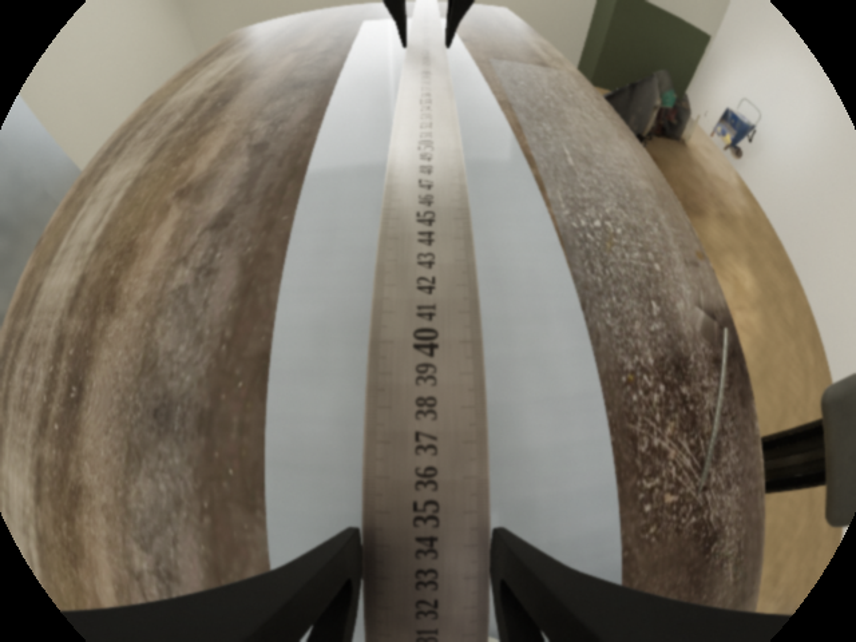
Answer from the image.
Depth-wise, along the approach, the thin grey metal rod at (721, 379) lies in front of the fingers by 9.0 cm.
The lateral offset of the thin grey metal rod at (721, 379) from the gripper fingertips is 21.2 cm to the right.
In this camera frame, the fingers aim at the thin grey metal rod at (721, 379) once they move up.
